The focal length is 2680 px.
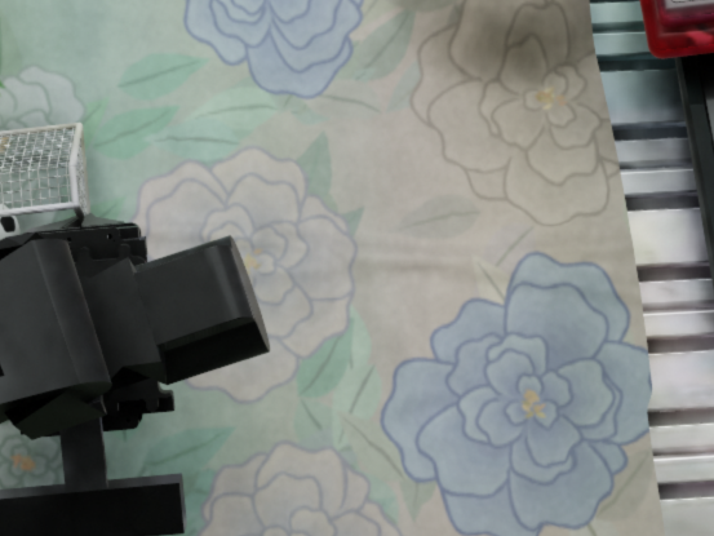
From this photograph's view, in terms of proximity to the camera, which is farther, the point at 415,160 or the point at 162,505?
the point at 415,160

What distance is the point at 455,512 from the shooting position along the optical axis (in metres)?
1.424

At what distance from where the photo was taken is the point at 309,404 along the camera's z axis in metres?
1.431

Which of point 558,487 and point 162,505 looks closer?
point 162,505

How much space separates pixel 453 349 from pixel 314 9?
8.09 inches

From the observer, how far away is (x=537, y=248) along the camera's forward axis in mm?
1461

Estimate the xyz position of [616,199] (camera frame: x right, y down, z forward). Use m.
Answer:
(0.143, -0.038, 1.472)

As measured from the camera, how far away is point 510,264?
1.457 m

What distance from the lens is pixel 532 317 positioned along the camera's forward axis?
1.452 m

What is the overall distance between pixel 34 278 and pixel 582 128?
1.423ft

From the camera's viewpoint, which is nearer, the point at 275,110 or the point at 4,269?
the point at 4,269

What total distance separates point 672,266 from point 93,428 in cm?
36.3

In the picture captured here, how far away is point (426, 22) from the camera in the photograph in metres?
1.478

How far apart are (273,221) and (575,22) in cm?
20.1

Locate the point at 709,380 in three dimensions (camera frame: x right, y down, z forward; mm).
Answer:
(192, 61, 1454)

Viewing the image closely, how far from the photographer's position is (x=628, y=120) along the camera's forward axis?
148.5 centimetres

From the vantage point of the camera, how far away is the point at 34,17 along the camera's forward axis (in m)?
1.468
